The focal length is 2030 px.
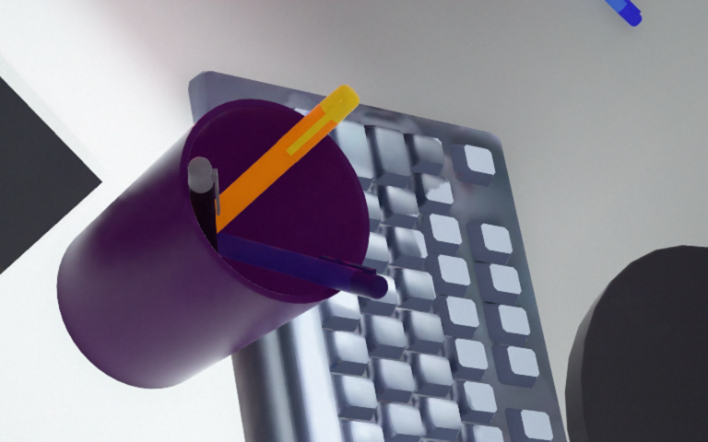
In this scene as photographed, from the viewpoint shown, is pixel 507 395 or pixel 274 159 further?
pixel 507 395

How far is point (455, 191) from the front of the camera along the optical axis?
0.905 m

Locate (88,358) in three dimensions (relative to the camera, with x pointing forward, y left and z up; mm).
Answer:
(777, 102, -53)

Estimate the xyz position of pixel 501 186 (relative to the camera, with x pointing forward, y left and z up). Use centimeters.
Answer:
(92.3, -6.7, 1.6)

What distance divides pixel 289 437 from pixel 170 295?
0.103m

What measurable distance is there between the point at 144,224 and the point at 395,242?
0.550ft

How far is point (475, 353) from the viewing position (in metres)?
0.864

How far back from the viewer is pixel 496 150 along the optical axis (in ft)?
3.052

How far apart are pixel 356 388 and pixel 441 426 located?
0.140 ft

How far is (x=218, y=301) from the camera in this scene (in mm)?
715

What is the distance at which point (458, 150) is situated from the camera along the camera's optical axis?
91.0cm

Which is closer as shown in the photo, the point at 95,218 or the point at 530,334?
the point at 95,218

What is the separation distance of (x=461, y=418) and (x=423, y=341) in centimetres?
3.6

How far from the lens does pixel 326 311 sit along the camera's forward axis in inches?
32.61

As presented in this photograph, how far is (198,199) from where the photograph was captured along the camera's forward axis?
2.312ft

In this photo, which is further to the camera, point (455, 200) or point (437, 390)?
point (455, 200)

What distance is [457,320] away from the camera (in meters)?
0.865
